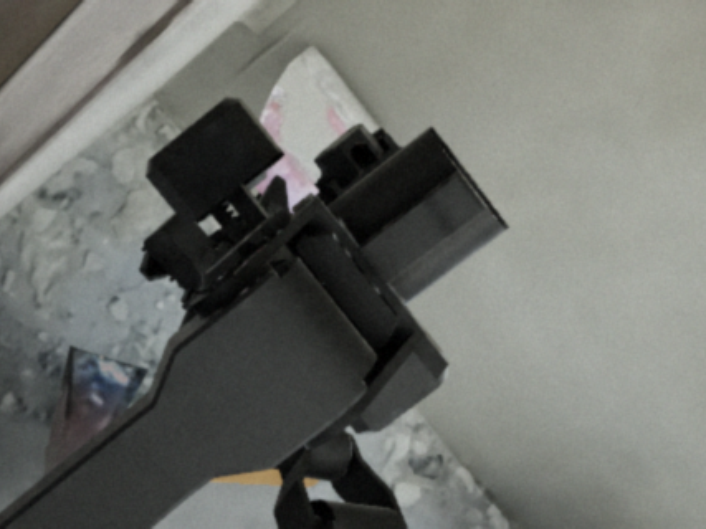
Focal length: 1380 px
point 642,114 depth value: 4 feet
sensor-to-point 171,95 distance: 5 feet
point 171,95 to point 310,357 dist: 3 feet
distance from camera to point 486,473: 5 feet
